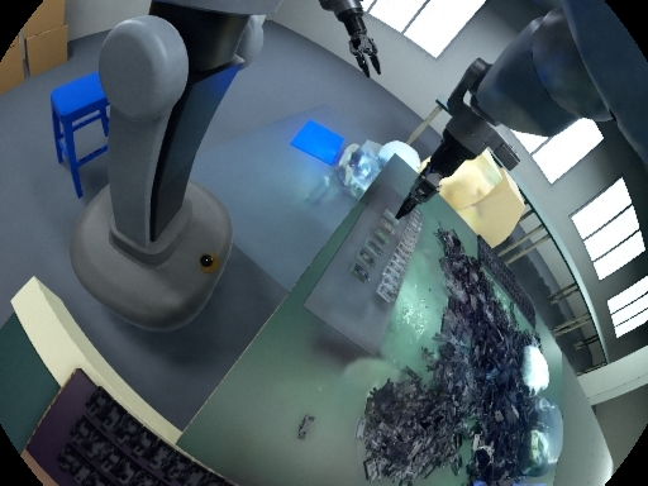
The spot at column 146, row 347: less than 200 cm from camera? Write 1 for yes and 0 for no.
1

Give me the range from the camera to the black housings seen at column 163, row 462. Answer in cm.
14.3

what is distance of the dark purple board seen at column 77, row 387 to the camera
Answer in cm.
13.5

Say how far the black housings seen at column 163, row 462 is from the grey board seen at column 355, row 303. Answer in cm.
32.1

